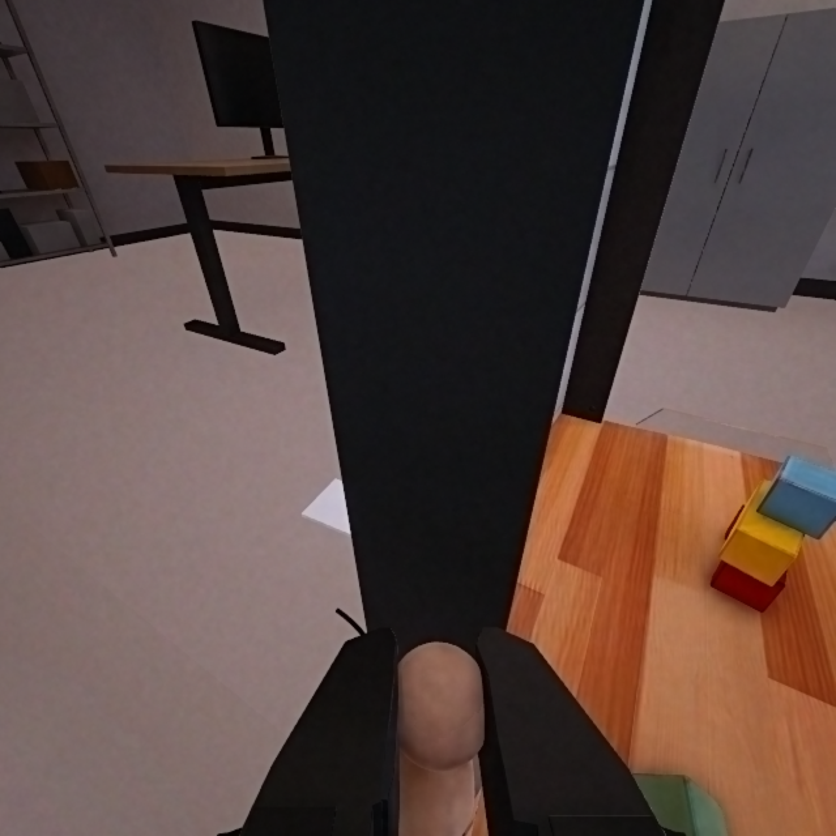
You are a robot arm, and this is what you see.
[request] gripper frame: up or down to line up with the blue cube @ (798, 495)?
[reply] The gripper should go down.
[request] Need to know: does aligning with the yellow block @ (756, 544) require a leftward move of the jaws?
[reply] no
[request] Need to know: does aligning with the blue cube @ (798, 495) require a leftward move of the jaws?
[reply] no
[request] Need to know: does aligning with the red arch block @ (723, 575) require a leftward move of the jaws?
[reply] no
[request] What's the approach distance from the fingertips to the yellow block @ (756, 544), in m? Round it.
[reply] About 0.14 metres.
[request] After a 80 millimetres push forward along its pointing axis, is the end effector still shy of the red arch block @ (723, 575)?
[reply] yes
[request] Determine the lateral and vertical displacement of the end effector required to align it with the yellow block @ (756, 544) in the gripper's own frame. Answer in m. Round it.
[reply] You'd move 0.19 metres right and 0.04 metres down.
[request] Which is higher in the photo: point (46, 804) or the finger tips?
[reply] In the photo, the finger tips appear higher than point (46, 804).
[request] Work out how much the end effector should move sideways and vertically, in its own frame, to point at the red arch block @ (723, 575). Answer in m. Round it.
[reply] Shift 0.19 metres right and 0.07 metres down.
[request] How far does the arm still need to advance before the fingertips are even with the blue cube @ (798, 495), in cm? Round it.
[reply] I'd say 14 centimetres.
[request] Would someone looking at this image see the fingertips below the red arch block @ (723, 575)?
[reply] Yes.
